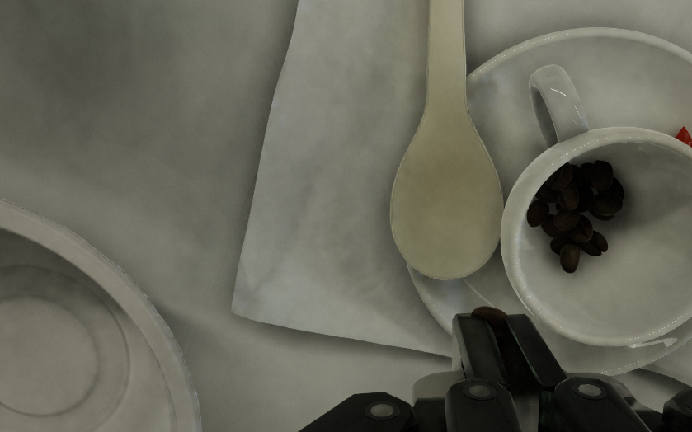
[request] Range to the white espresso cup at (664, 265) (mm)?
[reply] 208 mm
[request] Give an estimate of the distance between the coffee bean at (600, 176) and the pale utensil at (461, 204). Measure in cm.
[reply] 4.6 cm
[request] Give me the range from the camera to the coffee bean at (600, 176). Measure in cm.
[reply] 21.6 cm
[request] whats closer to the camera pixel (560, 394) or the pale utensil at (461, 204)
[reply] pixel (560, 394)
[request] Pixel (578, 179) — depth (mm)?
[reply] 221 mm
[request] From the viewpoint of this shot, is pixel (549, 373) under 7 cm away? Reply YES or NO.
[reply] NO
